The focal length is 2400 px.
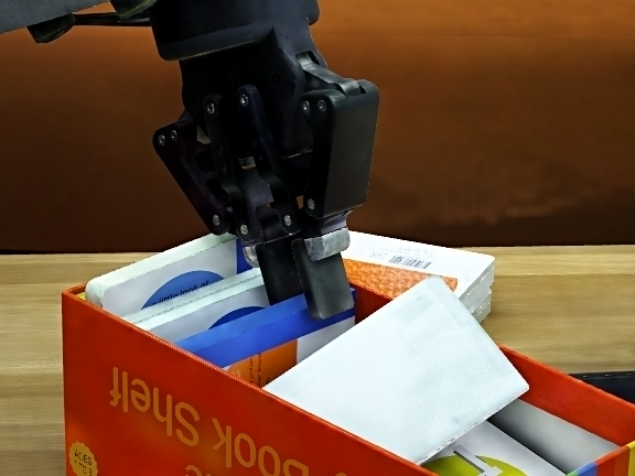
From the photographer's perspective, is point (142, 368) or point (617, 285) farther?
point (617, 285)

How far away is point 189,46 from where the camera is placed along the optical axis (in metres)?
1.04

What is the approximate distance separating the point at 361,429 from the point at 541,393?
7.9 cm

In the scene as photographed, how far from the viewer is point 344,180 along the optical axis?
1040 mm

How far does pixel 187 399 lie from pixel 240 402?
3.5cm

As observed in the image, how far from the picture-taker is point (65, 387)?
3.601 ft

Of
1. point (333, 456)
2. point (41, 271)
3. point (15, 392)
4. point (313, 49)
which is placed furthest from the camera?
point (41, 271)

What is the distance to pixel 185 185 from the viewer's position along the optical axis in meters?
1.11

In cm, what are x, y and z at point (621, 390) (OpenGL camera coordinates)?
(15.3, -7.7, -120.8)

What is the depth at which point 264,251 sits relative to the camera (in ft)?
3.56

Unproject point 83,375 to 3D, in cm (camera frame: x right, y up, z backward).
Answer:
(-10.6, -6.2, -108.5)

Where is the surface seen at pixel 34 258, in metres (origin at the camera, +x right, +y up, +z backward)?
(-0.158, -0.011, -1.343)

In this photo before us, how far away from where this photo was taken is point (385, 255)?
1295 mm

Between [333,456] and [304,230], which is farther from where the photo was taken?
[304,230]

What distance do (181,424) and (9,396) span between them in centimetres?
17.6

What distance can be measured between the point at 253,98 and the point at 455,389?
157mm

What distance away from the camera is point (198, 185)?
1.10 meters

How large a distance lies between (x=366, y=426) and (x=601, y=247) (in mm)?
394

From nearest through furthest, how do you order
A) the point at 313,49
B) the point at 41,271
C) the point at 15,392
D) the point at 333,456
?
the point at 333,456 → the point at 313,49 → the point at 15,392 → the point at 41,271

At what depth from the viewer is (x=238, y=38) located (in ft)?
3.40

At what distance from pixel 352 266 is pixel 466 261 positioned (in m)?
0.06

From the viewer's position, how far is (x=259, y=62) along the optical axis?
1.05m
